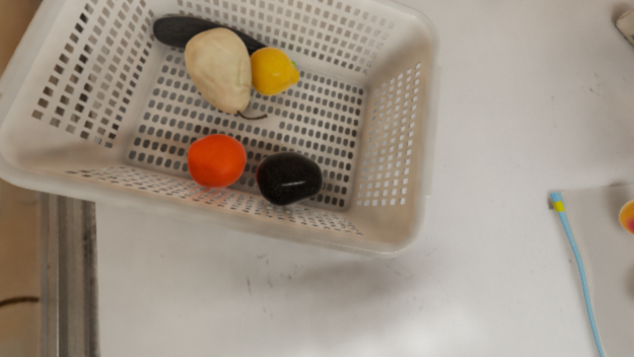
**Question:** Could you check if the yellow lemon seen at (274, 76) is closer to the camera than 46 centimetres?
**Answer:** yep

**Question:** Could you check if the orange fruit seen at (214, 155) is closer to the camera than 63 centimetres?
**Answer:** yep

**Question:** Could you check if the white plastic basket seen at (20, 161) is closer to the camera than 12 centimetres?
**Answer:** nope

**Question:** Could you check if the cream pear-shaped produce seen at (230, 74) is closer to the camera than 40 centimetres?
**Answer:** yep

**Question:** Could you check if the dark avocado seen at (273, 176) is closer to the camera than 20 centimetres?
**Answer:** nope

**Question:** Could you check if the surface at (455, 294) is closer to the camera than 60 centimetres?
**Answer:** yep

